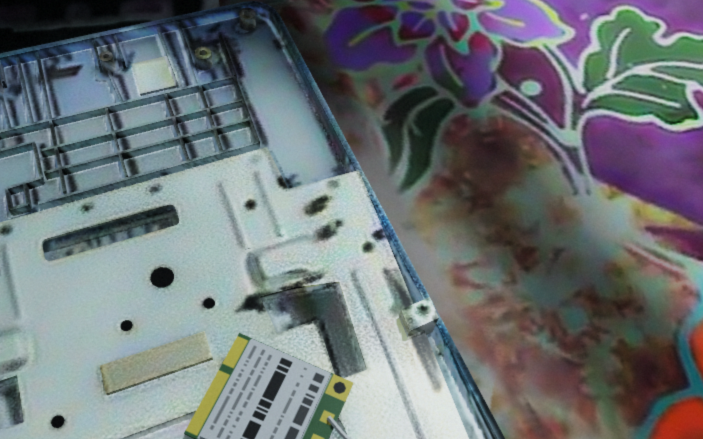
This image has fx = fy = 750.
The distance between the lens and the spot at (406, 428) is 6.8 inches.
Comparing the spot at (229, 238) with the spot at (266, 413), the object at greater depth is the spot at (229, 238).
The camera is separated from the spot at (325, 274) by 7.6 inches.
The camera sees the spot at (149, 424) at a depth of 6.7 inches.
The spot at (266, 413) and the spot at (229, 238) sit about 1.9 inches from each other.
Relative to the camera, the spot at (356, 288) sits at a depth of 7.6 inches.
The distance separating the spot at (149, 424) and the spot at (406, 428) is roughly 2.3 inches.
